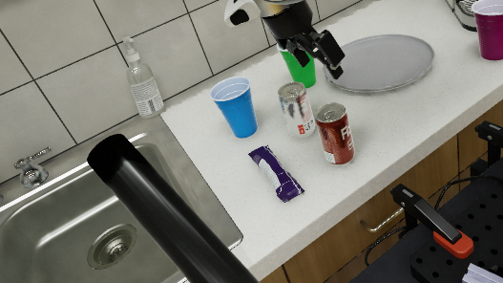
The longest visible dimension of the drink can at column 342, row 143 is eleven centimetres.
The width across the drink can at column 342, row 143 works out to five centimetres.
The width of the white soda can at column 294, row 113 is five centimetres.
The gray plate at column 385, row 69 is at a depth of ninety-one centimetres.
